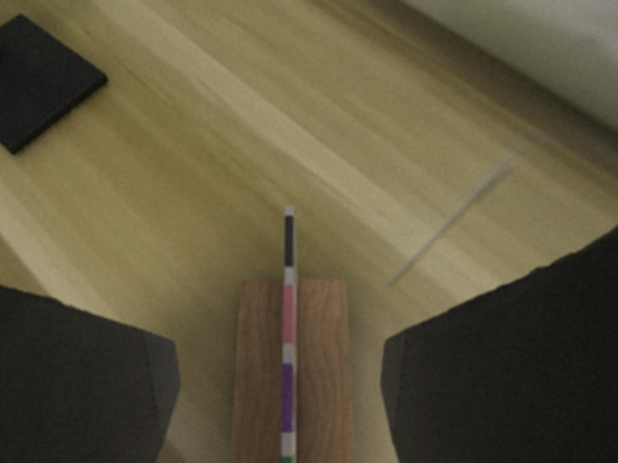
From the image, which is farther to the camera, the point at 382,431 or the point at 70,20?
the point at 70,20

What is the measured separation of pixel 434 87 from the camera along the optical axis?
0.950 ft

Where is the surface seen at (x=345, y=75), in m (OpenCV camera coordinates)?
(0.024, -0.104, 0.293)

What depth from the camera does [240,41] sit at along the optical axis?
1.003ft

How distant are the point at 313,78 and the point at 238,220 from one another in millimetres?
113

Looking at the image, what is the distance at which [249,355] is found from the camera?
0.194 meters

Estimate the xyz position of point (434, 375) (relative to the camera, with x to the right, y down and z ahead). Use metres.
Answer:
(0.016, 0.019, 0.058)

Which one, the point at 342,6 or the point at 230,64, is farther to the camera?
the point at 342,6

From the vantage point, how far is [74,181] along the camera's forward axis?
25.8cm

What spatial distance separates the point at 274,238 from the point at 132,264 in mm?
78

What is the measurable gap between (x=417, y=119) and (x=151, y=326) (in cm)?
19.9

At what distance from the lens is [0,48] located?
0.948 feet

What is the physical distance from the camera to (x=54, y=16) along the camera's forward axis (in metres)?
0.315

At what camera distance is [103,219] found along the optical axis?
0.248m

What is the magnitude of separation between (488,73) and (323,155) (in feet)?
0.422

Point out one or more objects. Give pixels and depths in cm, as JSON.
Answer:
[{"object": "flat rectangular board", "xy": [285, 434], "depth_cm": 12.5}]

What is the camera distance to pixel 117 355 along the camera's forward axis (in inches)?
2.36

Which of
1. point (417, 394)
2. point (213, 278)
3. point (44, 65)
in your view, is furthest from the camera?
point (44, 65)
